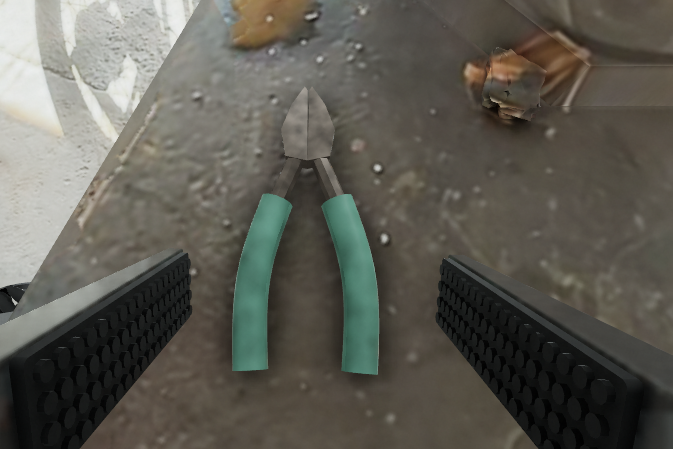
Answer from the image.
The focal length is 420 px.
width (the small crumpled scrap located at [508, 80]) (m): 0.021
sensor-to-small crumpled scrap located at [508, 80] distance (m): 0.174
estimated 3D distance, the small crumpled scrap located at [508, 80] to the green handled wire cutters located at [345, 210] (m): 0.091
